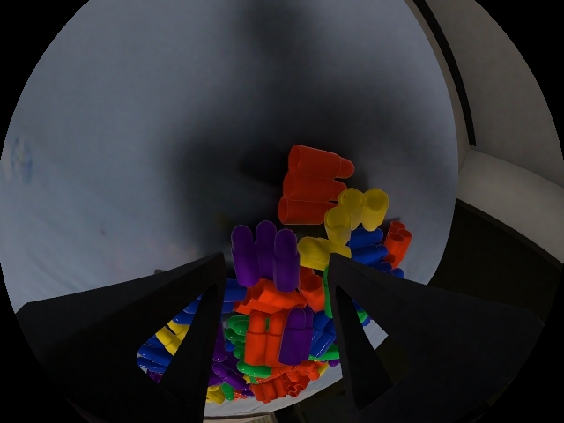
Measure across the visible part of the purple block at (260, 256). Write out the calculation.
Real span ≈ 3.7 cm
Edges: (231, 256), (300, 256)
Span in the image = 300 − 231 = 69 px
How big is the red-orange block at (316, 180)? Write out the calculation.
Real span ≈ 4.1 cm
Edges: (308, 224), (323, 150)
Span in the image = √((323 − 308)² + (224 − 150)²) = 76 px
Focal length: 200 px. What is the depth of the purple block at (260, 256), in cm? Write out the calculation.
Distance = focal length × real span / span in the image = 200 × 3.7 / 69 = 10.7 cm
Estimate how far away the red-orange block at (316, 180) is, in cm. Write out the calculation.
Distance = focal length × real span / span in the image = 200 × 4.1 / 76 = 10.8 cm
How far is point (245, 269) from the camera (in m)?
0.106
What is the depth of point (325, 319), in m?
0.126
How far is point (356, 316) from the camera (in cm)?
6.2
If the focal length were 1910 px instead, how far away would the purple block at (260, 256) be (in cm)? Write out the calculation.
Distance = focal length × real span / span in the image = 1910 × 3.7 / 69 = 102.4 cm
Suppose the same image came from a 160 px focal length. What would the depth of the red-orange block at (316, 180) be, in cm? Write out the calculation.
Distance = focal length × real span / span in the image = 160 × 4.1 / 76 = 8.6 cm
